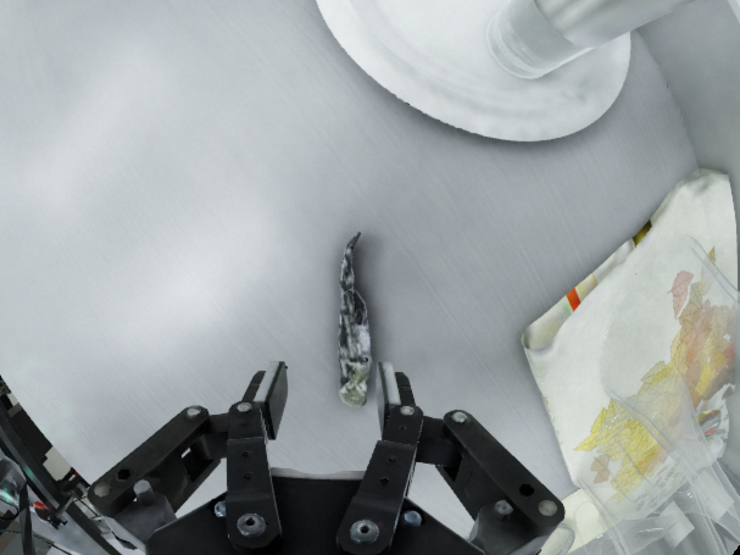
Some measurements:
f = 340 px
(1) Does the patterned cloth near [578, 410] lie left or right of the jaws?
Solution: right
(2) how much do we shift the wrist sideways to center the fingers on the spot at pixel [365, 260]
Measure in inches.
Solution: 0.7 inches to the right
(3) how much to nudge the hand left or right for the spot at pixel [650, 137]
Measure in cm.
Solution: 24.2 centimetres to the right
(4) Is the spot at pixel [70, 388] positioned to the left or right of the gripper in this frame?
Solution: left
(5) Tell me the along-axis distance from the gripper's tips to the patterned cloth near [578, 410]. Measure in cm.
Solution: 4.3 centimetres
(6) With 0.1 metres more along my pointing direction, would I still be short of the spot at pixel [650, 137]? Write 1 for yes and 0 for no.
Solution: 0
